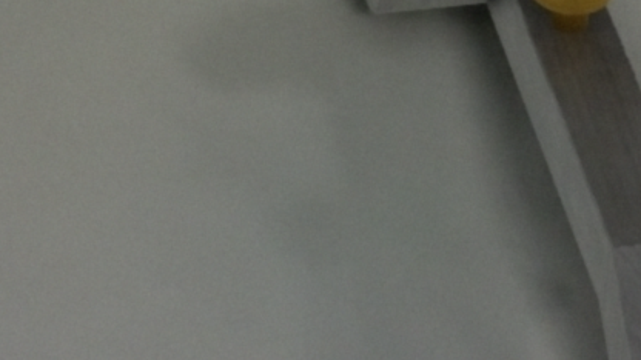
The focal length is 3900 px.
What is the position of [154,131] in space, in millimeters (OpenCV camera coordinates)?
(-23, -7, 535)

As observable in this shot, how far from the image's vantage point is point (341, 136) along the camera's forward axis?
536 millimetres

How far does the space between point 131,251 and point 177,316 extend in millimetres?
13

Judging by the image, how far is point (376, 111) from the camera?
0.540 metres

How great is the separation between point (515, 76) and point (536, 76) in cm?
1.4

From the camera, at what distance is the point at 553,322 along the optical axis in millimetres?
513

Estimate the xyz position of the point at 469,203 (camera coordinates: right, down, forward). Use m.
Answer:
(0.020, 0.003, 0.528)

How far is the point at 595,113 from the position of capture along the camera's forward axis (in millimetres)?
508

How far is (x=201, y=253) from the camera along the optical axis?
51.9 centimetres

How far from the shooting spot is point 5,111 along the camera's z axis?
0.536 m

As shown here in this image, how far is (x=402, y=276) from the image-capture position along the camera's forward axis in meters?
0.517

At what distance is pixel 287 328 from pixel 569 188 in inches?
1.62

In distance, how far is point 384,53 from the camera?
1.798 feet

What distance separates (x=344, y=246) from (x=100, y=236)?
32mm

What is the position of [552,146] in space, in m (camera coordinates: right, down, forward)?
(0.031, -0.004, 0.514)

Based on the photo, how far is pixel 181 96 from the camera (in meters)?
0.540

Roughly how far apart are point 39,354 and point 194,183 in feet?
0.123
